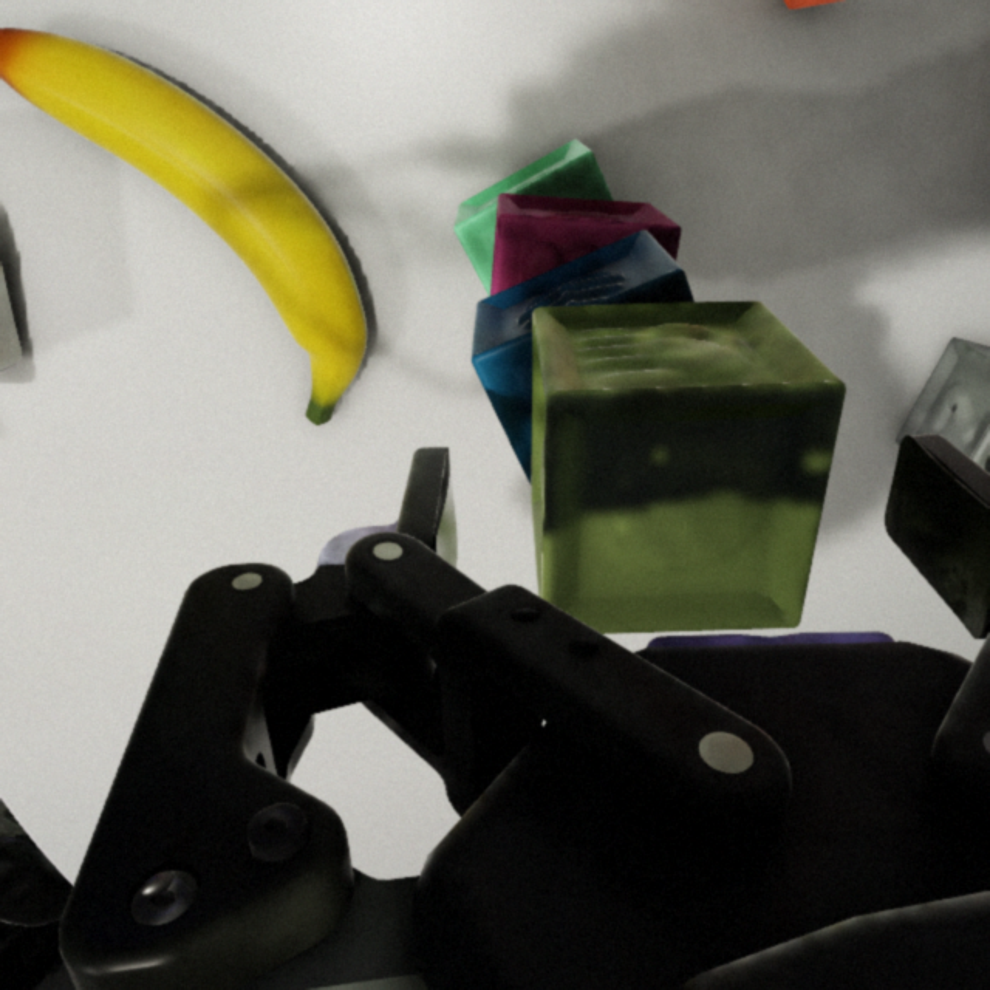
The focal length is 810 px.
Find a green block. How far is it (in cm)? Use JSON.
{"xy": [471, 223], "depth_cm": 28.5}
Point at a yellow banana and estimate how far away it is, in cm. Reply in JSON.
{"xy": [336, 342], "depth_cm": 33.0}
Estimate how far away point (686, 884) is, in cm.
7.0
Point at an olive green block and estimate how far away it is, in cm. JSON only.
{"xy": [686, 423], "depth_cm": 15.0}
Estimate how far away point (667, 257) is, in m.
0.199
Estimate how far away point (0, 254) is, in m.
0.343
